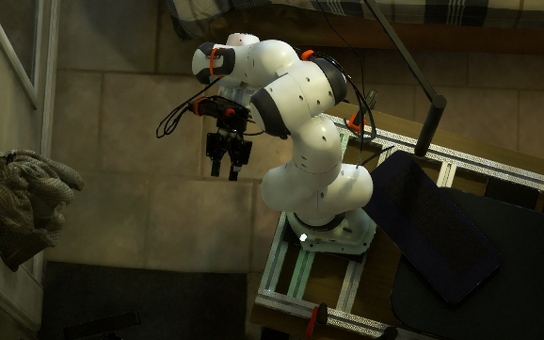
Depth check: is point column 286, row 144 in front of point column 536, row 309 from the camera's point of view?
No.
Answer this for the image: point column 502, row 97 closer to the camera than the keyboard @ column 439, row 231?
No.
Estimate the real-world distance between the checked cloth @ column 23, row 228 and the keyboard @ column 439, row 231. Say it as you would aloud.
Three feet.
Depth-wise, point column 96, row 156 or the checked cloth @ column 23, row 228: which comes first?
The checked cloth @ column 23, row 228.
